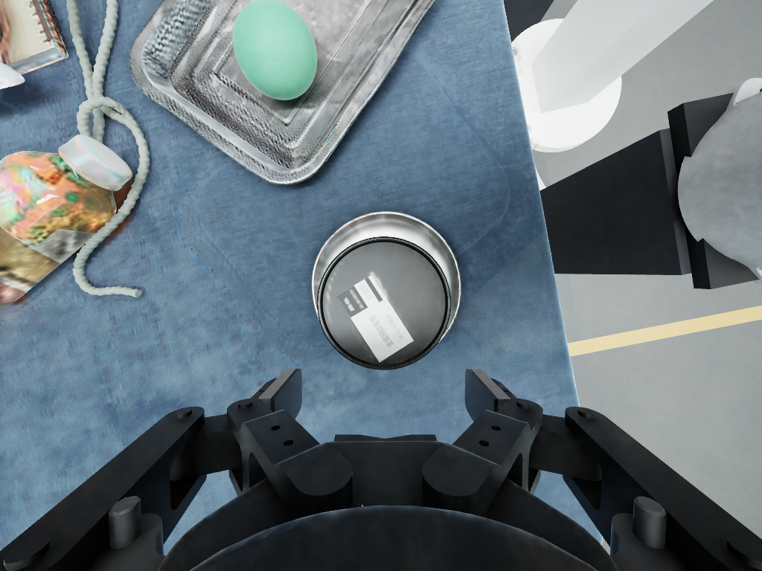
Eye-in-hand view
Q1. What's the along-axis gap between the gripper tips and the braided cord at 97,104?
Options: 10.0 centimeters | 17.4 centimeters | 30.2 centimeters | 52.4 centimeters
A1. 10.0 centimeters

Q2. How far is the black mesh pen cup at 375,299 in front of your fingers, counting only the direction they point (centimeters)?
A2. 2.3 centimeters

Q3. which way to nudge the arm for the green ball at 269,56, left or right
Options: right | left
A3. left

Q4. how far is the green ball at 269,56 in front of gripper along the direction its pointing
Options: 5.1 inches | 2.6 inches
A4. 2.6 inches

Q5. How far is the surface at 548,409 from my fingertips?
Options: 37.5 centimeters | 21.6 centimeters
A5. 21.6 centimeters

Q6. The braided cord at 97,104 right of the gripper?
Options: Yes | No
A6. No

